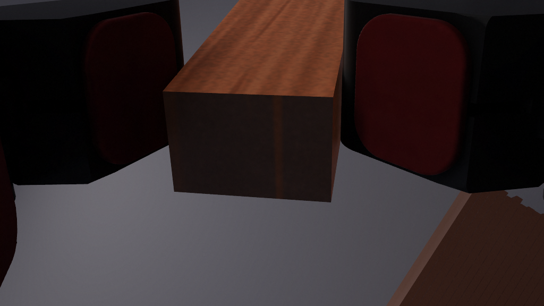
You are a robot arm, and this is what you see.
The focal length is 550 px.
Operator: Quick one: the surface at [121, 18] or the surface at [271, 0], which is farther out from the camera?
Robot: surface at [271, 0]
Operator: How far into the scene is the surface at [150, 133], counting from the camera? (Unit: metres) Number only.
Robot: 0.139
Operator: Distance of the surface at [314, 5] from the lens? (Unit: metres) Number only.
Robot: 0.195
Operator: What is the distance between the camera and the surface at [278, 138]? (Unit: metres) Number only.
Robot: 0.135
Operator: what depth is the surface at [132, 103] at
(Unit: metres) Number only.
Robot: 0.131
